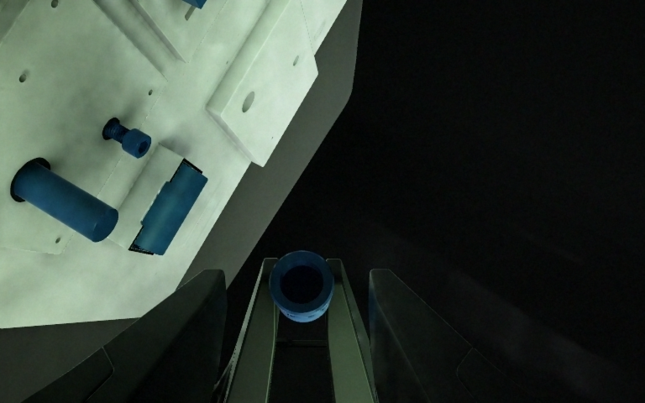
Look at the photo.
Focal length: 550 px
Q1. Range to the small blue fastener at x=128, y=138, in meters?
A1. ~0.268 m

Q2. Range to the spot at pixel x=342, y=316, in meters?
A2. ~0.135 m

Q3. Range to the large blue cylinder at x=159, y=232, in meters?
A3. ~0.343 m

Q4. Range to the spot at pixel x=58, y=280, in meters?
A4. ~0.320 m

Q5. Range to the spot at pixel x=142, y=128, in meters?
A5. ~0.321 m

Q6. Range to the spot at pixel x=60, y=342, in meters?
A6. ~0.374 m

